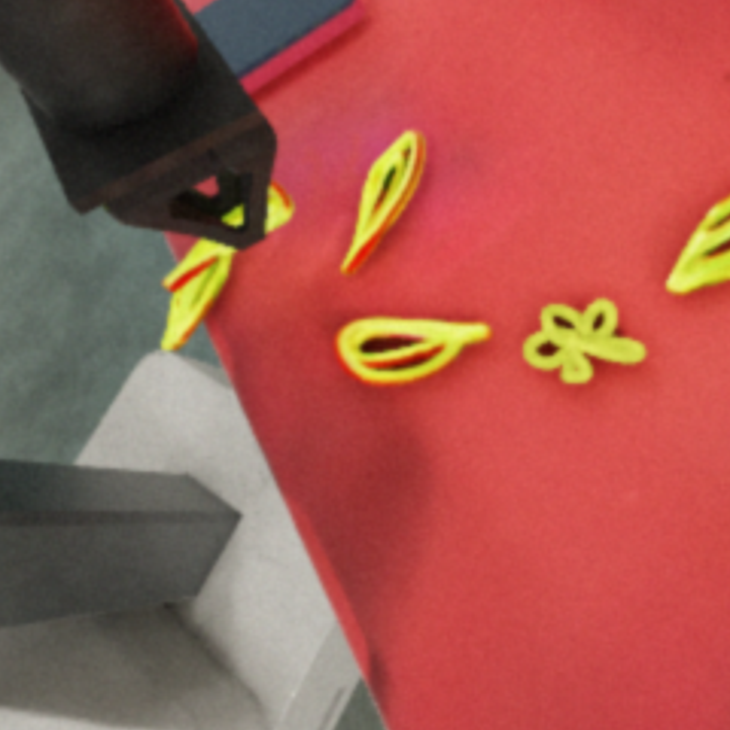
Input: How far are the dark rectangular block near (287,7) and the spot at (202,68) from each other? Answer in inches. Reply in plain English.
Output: Close to 7.2 inches.
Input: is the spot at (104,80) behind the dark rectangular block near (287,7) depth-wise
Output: No
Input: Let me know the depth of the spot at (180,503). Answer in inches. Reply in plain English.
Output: Somewhere near 32.8 inches.
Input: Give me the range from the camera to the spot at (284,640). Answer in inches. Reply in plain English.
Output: It's 32.2 inches away.
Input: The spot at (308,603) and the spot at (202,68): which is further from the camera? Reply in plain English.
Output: That would be the spot at (308,603).
